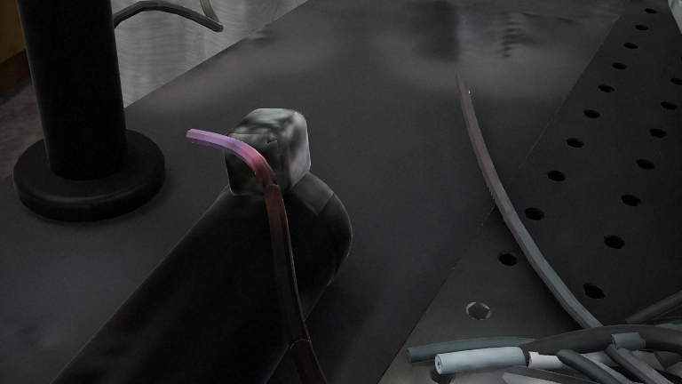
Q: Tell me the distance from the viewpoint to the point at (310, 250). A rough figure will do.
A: 0.19m
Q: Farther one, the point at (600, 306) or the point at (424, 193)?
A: The point at (424, 193)
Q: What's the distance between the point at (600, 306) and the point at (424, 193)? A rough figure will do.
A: 0.08m
